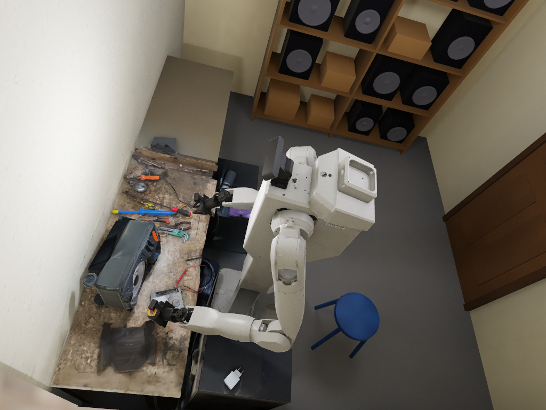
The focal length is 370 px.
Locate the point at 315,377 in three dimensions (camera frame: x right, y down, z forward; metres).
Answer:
(0.300, 1.220, 2.582)

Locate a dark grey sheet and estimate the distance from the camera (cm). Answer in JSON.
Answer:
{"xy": [136, 353], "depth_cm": 169.2}

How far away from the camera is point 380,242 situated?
336.6cm

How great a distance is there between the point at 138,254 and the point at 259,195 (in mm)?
673

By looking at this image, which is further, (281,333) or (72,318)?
(72,318)

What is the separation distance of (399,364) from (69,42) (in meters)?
2.866

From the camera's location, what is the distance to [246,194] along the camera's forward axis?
6.191ft

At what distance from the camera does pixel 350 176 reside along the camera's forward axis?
1.258 meters

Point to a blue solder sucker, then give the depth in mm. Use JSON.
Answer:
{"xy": [145, 211], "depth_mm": 2067}

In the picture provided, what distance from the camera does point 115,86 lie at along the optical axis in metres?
1.692

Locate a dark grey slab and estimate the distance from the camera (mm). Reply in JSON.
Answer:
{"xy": [159, 144], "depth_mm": 2321}

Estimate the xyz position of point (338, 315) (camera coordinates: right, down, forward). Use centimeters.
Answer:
(42.9, 72.3, 239.8)

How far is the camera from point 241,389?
5.094 ft

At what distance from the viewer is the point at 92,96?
143.0 cm

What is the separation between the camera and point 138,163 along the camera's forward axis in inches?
89.39

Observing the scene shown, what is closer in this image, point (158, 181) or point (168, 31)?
point (158, 181)

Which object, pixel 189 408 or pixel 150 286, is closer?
pixel 150 286

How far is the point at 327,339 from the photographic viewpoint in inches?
99.17

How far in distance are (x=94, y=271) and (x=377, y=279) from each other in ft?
7.504

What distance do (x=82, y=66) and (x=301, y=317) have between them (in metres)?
1.201
